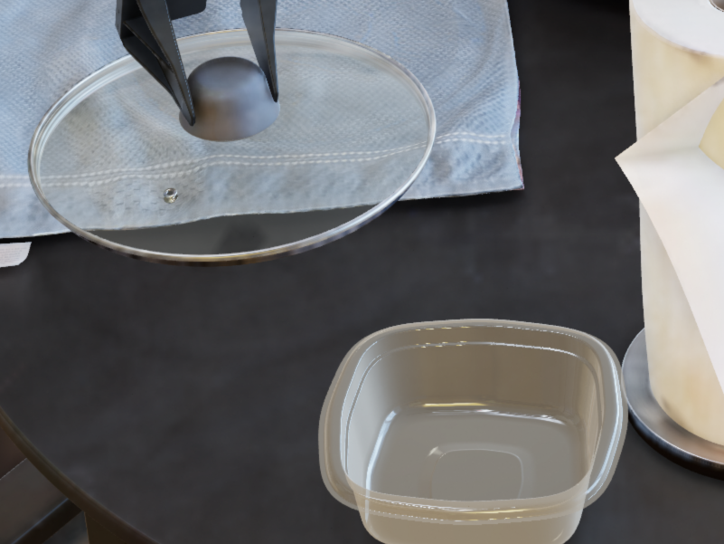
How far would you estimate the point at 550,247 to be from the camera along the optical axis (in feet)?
6.570

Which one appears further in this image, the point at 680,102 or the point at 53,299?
the point at 53,299

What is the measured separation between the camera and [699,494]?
5.934 ft

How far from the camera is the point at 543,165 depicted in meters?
2.074

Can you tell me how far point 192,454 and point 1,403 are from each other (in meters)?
0.134

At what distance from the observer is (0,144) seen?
211.1 centimetres

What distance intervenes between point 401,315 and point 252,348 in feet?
0.321

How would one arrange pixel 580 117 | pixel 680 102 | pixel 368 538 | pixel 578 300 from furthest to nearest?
1. pixel 580 117
2. pixel 578 300
3. pixel 368 538
4. pixel 680 102

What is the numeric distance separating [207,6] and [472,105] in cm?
23.6

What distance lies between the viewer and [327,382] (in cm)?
191.0

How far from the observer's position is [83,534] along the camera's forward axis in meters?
2.911

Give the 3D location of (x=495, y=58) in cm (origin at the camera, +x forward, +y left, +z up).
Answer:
(216.7, -9.4, 15.0)

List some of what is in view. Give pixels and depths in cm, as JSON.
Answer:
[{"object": "lid", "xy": [328, 151], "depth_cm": 196.2}, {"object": "clear plastic container", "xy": [526, 452], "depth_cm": 184.6}]

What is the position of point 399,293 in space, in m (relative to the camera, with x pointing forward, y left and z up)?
(1.975, -0.024, -0.014)

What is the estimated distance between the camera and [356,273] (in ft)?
6.541

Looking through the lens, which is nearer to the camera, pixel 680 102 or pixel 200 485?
pixel 680 102

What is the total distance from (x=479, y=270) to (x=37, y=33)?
0.424 metres

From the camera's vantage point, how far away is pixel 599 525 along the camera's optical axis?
1.793 m
